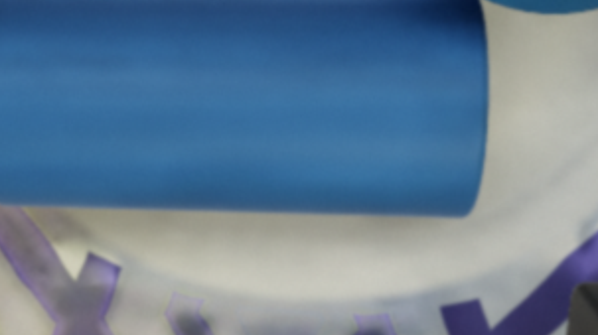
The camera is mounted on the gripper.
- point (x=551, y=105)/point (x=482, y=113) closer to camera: point (x=482, y=113)
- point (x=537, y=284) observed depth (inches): 7
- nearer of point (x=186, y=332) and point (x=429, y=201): point (x=429, y=201)
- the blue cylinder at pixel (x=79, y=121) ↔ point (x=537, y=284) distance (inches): 3
